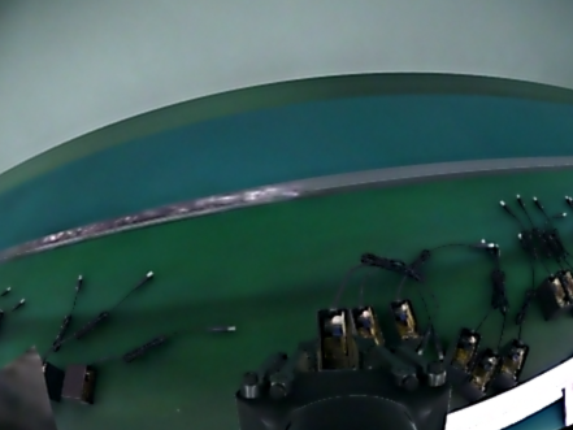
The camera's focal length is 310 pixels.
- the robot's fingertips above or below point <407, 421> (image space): above
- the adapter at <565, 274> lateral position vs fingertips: right 34 cm
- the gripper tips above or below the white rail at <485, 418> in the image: above
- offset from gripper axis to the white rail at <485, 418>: right 16 cm / down 11 cm
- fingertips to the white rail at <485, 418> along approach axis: 2 cm
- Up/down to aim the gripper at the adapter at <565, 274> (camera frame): up
